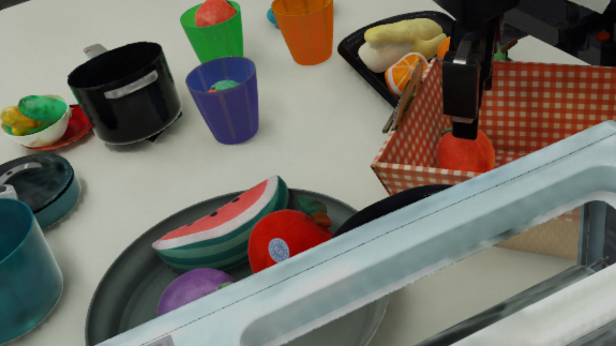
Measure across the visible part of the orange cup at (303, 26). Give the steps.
Actual size ≈ 6.9 cm
Edge pixels: (278, 26), (333, 26)
Size in the image = 333 − 278 = 55 px
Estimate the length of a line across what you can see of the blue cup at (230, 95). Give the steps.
Actual size ≈ 10.0 cm
Edge pixels: (212, 58), (251, 137)
Size in the image = √((251 − 212)² + (137 − 58)²) = 88 px
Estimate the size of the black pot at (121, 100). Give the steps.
Actual size ≈ 10.8 cm
Edge pixels: (81, 108), (172, 75)
Size in the image = √((172 − 81)² + (108 − 75)²) = 97 px
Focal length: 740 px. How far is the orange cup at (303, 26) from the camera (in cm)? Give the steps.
Distance = focal length × actual size ÷ size in the image = 740 × 6.9 ÷ 55 = 92.8 cm
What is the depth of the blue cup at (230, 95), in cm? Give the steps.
Distance = focal length × actual size ÷ size in the image = 740 × 10.0 ÷ 88 = 84.1 cm
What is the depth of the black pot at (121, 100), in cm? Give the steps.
Distance = focal length × actual size ÷ size in the image = 740 × 10.8 ÷ 97 = 82.4 cm
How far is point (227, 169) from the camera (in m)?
0.80
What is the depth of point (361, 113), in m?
0.85
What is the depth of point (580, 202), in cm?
40.6
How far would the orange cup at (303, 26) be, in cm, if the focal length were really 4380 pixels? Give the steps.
Distance = focal length × actual size ÷ size in the image = 4380 × 6.9 ÷ 55 = 549.5 cm
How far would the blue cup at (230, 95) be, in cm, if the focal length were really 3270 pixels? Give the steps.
Distance = focal length × actual size ÷ size in the image = 3270 × 10.0 ÷ 88 = 371.6 cm
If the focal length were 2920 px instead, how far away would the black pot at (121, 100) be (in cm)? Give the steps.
Distance = focal length × actual size ÷ size in the image = 2920 × 10.8 ÷ 97 = 325.1 cm
